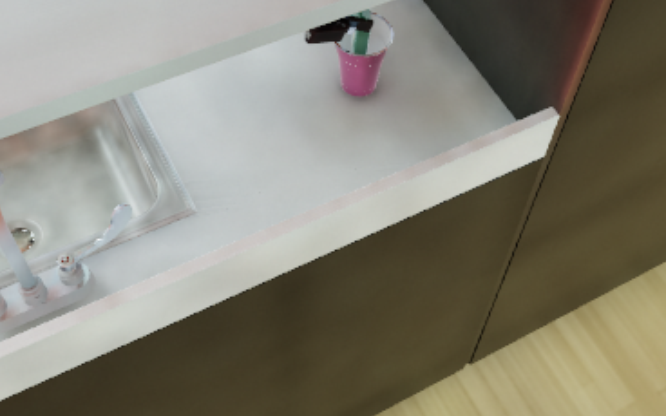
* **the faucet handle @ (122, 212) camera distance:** 121 cm
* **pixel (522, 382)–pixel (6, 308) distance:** 128 cm
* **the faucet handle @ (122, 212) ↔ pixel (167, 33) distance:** 42 cm
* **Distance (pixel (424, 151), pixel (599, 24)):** 35 cm
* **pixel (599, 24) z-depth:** 116 cm
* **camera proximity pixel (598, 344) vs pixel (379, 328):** pixel (379, 328)
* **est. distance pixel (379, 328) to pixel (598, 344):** 78 cm
